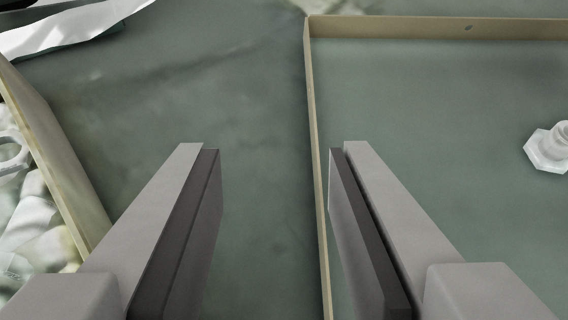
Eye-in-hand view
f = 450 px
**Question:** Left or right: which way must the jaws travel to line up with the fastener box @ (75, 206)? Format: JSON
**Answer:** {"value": "left"}

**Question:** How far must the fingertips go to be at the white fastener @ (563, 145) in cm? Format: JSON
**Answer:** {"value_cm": 12.6}

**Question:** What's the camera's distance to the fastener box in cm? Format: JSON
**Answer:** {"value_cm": 12.5}

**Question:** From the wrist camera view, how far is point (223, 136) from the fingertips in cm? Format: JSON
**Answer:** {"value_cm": 10.5}

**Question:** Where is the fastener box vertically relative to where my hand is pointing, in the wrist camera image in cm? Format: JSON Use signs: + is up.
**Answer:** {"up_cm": -2.4}

